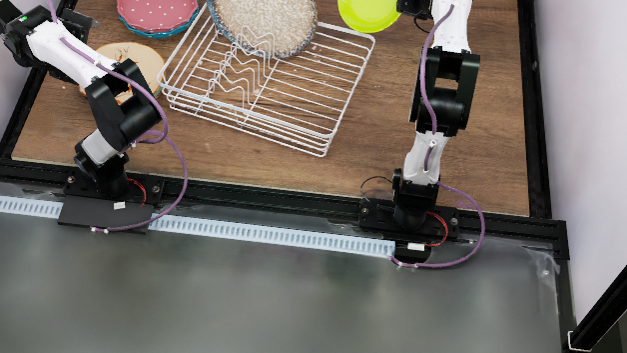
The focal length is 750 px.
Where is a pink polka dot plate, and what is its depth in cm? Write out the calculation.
Position in the image: (136, 7)
Edges: (117, 5), (197, 5)
Span in pixels = 197 − 117 = 80 px
True span ≈ 19.3 cm
Depth = focal length × true span / span in pixels = 750 × 19.3 / 80 = 180.9 cm
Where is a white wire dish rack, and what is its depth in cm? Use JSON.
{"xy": [223, 104], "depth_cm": 155.0}
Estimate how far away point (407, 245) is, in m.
1.515
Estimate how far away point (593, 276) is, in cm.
134.1
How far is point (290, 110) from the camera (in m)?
1.691
